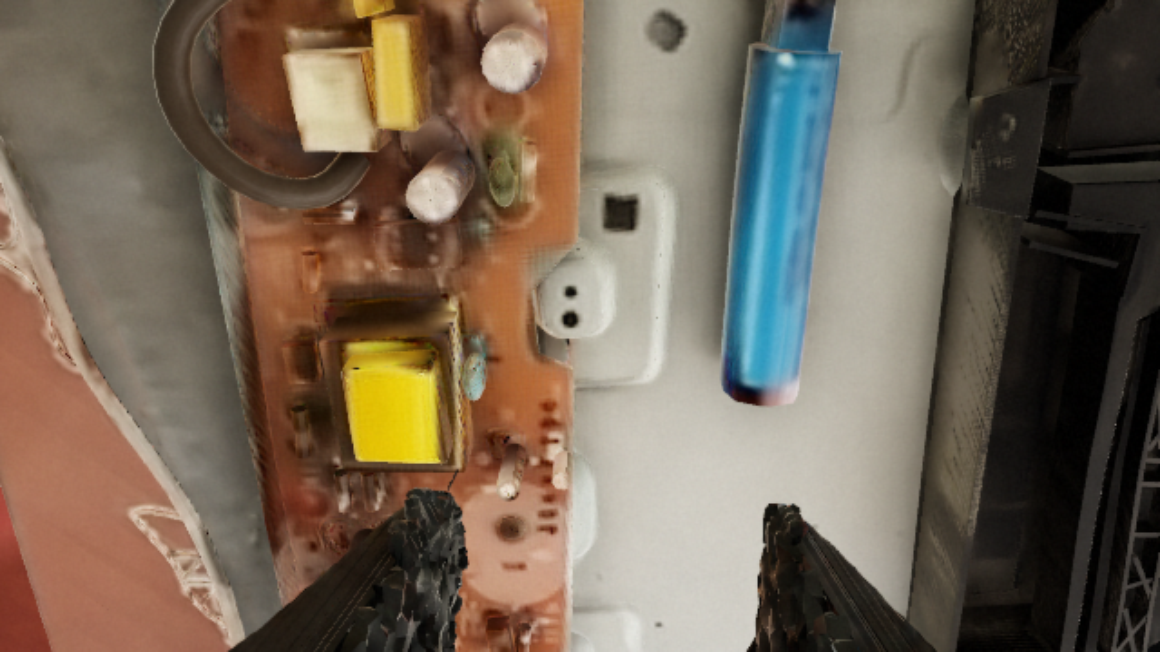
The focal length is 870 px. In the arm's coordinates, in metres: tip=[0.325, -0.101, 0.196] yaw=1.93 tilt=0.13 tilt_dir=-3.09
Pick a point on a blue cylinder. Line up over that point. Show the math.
Blue cylinder: at (785, 189)
Where the gripper would land: (601, 260)
Gap right in the picture ≈ 0.036 m
Gap up in the picture ≈ 0.021 m
Picture right, in the arm's axes = (cos(yaw), sin(yaw)) = (cos(1.93), sin(1.93)) = (-0.352, 0.936)
Picture up, in the arm's axes = (-sin(yaw), cos(yaw)) = (-0.936, -0.352)
Move = gap right * picture right + gap up * picture up = 0.036 * (-0.352, 0.936) + 0.021 * (-0.936, -0.352) = (-0.032, 0.026) m
Goal = tip + move = (0.325, -0.101) + (-0.032, 0.026) = (0.293, -0.075) m
Distance to move = sqrt((-0.032)^2 + 0.026^2) = 0.041 m
Lined up already (within 0.02 m)? 0.041 >= 0.02, so no
